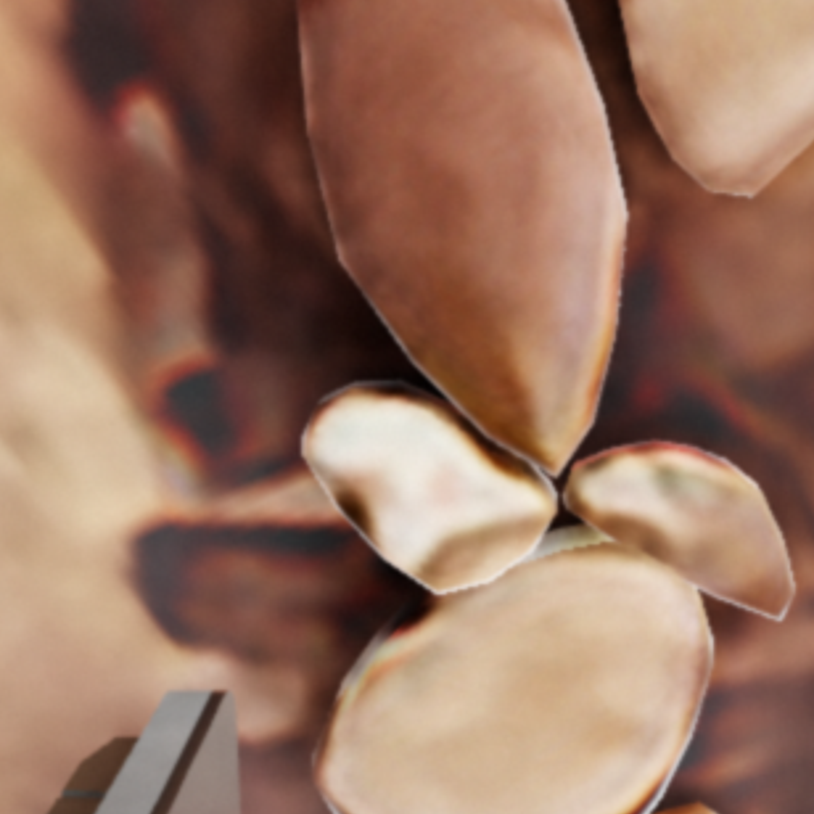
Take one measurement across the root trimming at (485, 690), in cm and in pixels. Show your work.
Physical span ≈ 4.0 cm
Edge pixels: (375, 635), (668, 781)
Span in pixels = √((668 - 375)² + (781 - 635)²) = 327 px
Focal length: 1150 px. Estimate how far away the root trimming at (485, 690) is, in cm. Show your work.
Depth = focal length × physical span / span in pixels = 1150 × 4.0 / 327 = 14.1 cm
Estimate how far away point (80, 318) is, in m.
0.127
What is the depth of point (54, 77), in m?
0.116
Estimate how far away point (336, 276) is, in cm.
12.5
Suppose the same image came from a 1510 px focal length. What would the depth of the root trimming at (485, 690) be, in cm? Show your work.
Depth = focal length × physical span / span in pixels = 1510 × 4.0 / 327 = 18.5 cm
